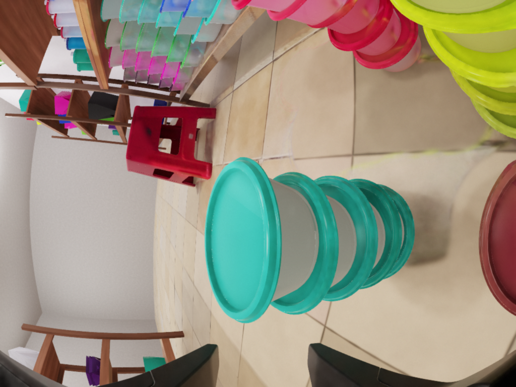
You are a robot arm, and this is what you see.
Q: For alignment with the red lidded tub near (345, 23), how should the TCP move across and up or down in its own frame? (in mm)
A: The gripper should go 122 mm right and 325 mm up.
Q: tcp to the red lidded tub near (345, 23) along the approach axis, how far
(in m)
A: 0.13 m.
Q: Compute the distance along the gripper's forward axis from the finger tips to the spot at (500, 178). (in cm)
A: About 4 cm.
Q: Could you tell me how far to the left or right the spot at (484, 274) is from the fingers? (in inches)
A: Just about 8 in right.
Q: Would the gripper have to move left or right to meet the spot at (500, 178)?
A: Right, I think.
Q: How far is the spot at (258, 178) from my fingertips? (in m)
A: It measures 0.11 m.
